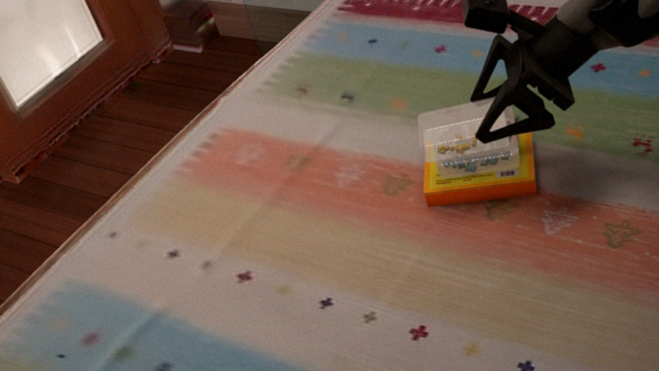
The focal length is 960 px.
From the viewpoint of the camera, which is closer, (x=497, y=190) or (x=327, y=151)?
(x=497, y=190)

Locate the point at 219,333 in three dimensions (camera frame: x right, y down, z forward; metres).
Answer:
(-0.121, 0.162, 1.052)

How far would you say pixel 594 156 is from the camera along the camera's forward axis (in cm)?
111.6

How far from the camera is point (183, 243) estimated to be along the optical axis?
1.19m

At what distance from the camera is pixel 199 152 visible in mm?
1329

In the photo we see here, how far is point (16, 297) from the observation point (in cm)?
119.0

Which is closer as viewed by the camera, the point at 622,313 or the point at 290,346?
the point at 622,313

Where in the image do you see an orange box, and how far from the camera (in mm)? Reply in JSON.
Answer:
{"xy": [458, 185], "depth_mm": 1100}

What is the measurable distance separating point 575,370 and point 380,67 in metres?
0.61

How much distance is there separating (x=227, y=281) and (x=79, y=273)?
0.687 ft

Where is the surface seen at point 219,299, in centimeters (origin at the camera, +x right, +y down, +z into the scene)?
(-12.6, 13.0, 109.4)

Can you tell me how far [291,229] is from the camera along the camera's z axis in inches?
45.45

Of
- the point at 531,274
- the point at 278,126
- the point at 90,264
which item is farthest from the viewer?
the point at 278,126

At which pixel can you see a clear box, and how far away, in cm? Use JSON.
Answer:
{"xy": [495, 165], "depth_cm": 109.4}

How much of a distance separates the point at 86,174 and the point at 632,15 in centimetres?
209.7

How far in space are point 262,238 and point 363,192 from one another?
0.445 ft

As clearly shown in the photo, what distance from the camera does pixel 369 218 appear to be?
113.4cm

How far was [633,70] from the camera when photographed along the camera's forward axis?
1.22m

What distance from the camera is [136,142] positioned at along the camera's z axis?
9.194 ft
